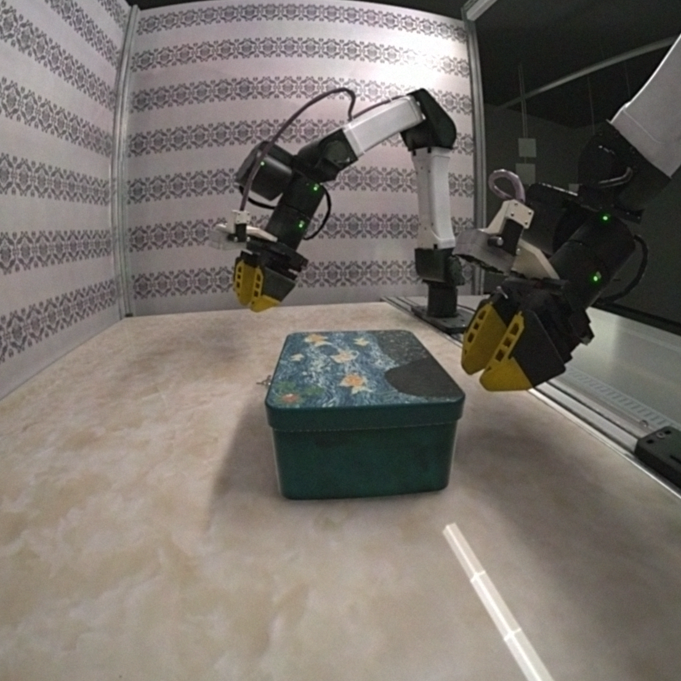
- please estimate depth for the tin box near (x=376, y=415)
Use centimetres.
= 21.1
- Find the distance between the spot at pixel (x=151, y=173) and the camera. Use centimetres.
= 81.2
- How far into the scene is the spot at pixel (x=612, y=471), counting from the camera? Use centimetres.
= 22.5
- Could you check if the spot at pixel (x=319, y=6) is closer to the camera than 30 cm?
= no
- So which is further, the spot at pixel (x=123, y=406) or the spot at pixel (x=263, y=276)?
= spot at pixel (x=263, y=276)
